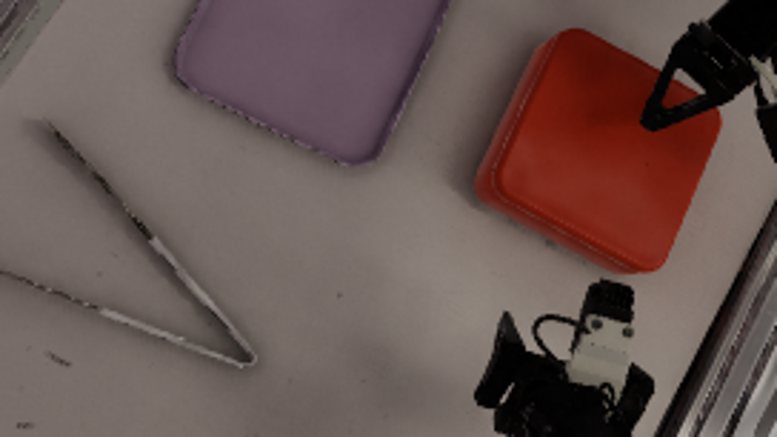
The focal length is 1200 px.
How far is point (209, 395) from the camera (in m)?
1.086
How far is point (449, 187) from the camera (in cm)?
116.5
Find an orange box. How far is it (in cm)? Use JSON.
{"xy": [484, 189], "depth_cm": 114.1}
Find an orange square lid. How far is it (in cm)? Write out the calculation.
Position in the image: (569, 115)
Opposite edges: (520, 105), (694, 192)
Apparent size = sqrt((694 - 520)^2 + (192 - 105)^2) = 195 px
Physical size: about 18.6 cm
Distance = focal length * physical size / apparent size = 1200 * 18.6 / 195 = 114.5 cm
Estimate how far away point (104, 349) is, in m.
1.077
